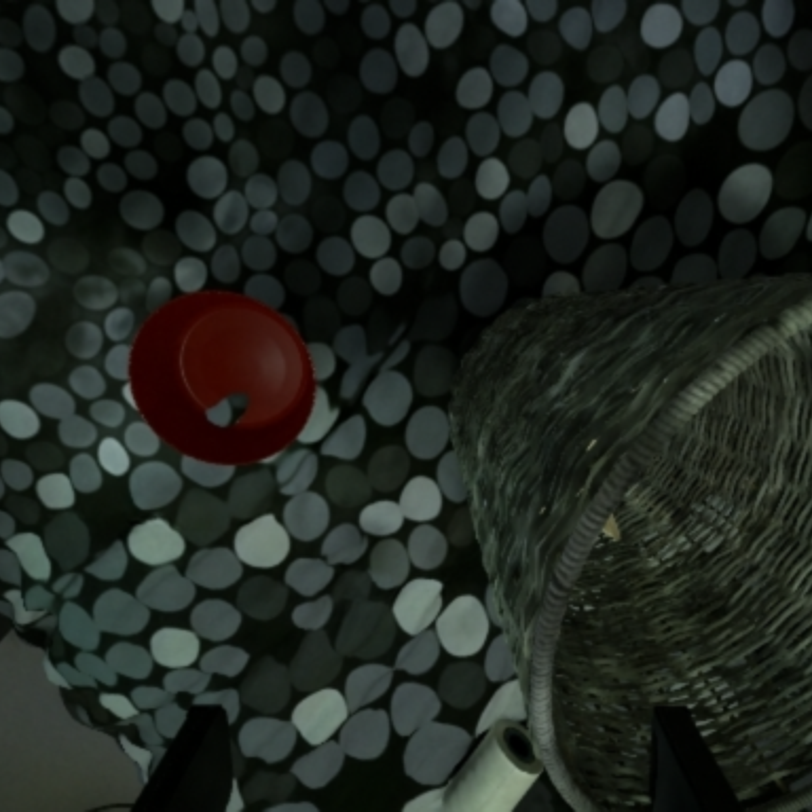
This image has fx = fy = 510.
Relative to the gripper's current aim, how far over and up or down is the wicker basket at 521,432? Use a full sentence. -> To line the gripper up with the wicker basket at 521,432, it should move 3.8 centimetres right and 2.7 centimetres up.
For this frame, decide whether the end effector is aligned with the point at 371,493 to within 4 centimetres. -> No
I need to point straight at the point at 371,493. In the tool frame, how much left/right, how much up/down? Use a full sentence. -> Aligning the claw with the point at 371,493 in the gripper frame takes 6.0 centimetres left and 7.1 centimetres down.
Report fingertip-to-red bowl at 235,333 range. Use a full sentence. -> Right now, the red bowl at 235,333 is 31.8 centimetres from the gripper tips.
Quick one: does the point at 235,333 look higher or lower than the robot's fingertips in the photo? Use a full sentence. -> In the photo, the point at 235,333 appears higher than the robot's fingertips.
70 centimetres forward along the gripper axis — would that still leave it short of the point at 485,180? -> No
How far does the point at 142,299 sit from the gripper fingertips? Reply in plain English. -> Straight-line range from the fingertips to the point at 142,299: 37.3 centimetres.
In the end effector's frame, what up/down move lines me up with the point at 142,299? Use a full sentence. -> In the tool frame, the vertical correction needed to align with the point at 142,299 is 8.9 centimetres up.
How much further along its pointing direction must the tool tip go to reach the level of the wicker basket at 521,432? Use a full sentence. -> Projected onto the approach axis, the distance from the fingertips to the wicker basket at 521,432 comes to 13.5 centimetres.
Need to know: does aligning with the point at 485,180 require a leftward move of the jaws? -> No
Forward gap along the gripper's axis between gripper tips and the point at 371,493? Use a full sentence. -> The gripper's remaining advance to be level with the point at 371,493 is 30.0 centimetres.
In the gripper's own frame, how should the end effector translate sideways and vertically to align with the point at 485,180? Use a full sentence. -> To center the point at 485,180 on the tool axis, the gripper moves 3.3 centimetres right and 17.7 centimetres up.
